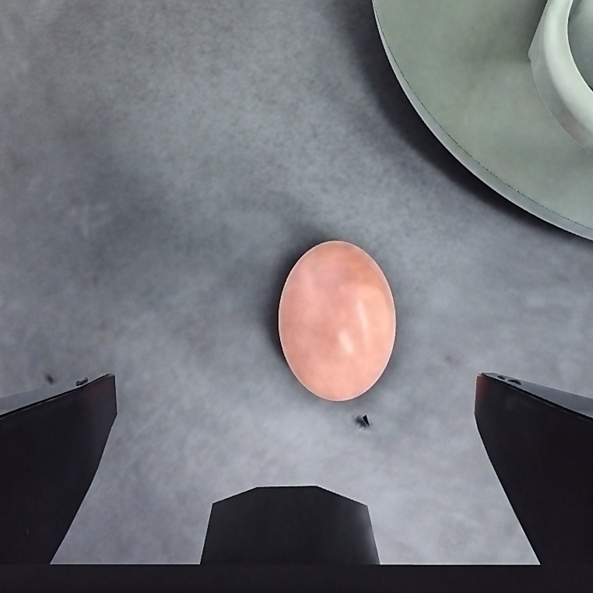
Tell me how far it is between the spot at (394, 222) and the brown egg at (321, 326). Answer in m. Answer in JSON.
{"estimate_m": 0.075}
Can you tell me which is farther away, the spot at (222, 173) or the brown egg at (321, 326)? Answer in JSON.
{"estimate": "spot at (222, 173)"}
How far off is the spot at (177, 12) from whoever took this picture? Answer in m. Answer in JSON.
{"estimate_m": 0.288}
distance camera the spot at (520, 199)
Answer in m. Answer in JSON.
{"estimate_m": 0.230}
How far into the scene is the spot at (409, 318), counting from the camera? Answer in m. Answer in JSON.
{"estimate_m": 0.250}
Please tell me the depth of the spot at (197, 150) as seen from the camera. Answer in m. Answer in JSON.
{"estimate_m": 0.270}
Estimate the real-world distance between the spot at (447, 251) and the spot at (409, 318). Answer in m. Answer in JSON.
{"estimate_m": 0.033}
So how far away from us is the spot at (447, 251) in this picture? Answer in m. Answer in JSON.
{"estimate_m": 0.258}
